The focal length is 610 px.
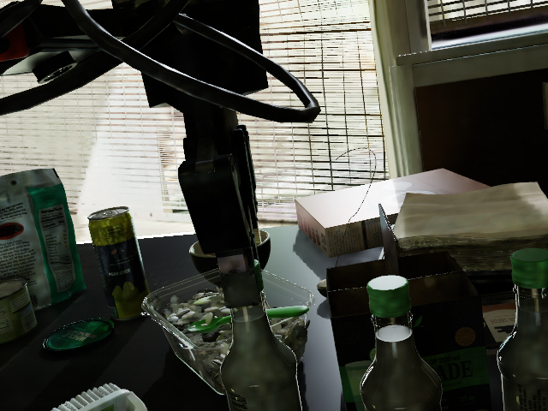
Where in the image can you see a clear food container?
(193, 287)

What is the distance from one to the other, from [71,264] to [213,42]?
2.312 ft

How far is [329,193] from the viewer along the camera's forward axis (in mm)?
1081

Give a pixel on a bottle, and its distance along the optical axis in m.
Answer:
[396, 362], 0.370 m

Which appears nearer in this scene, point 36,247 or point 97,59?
point 97,59

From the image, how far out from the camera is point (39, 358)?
743 mm

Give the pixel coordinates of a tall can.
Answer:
[118, 252]

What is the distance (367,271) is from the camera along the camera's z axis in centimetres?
56.2

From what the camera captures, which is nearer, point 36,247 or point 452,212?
point 452,212

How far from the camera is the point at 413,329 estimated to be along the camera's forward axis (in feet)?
1.49

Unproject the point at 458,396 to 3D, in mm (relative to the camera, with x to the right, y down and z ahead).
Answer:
(141, 146, 469)

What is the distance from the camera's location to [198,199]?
1.023 ft

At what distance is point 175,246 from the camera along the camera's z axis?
3.671 ft

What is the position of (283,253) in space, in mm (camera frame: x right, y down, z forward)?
(16, 76, 980)

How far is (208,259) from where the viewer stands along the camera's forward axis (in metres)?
0.81

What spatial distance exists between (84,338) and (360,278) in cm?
38.9

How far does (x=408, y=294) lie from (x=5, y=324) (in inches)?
24.51

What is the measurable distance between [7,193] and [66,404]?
0.41 metres

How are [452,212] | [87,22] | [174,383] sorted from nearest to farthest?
[87,22] < [174,383] < [452,212]

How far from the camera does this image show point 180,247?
1.11 metres
